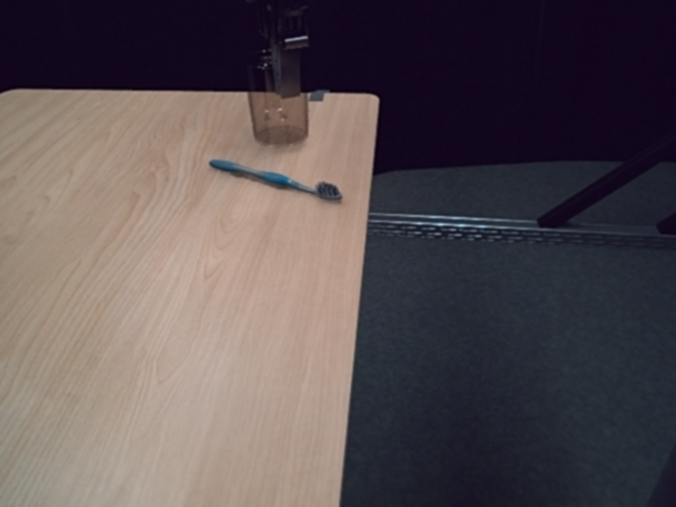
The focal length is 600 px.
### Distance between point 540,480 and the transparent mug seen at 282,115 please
2.6 feet

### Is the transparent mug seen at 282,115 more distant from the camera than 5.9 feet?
No

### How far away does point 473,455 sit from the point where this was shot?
3.7 feet

